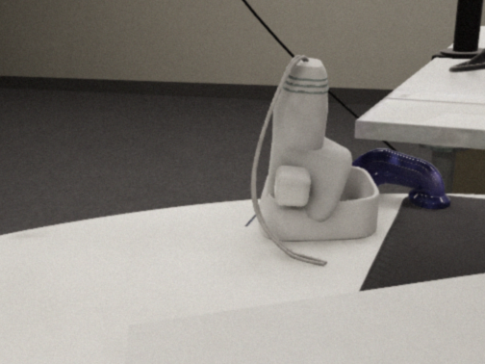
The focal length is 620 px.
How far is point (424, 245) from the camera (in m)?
0.419
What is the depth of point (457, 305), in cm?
24.5
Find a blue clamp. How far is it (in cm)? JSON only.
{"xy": [410, 175], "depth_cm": 49.3}
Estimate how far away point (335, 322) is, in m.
0.244
